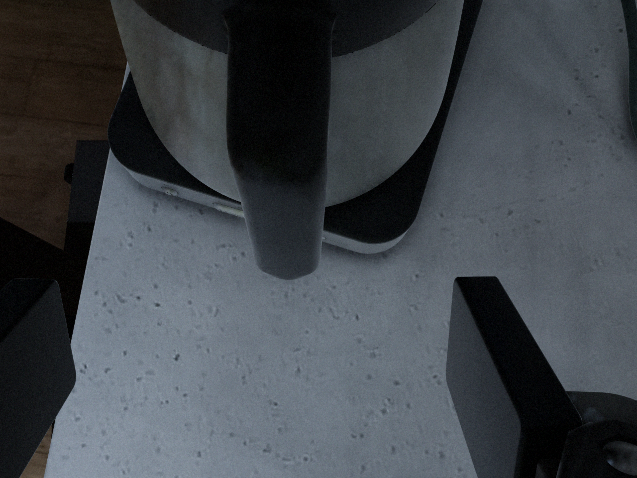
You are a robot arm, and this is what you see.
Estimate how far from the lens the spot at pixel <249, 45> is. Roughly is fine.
From where the picture was taken, the spot at pixel <249, 45> is about 15 cm away.
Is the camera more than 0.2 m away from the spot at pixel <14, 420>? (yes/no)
no
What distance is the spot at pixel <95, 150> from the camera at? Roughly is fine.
The distance between the lens and the spot at pixel <95, 150> is 121 cm.
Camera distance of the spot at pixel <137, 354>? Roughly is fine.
The spot at pixel <137, 354> sits 34 cm from the camera.
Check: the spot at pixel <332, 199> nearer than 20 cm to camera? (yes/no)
no
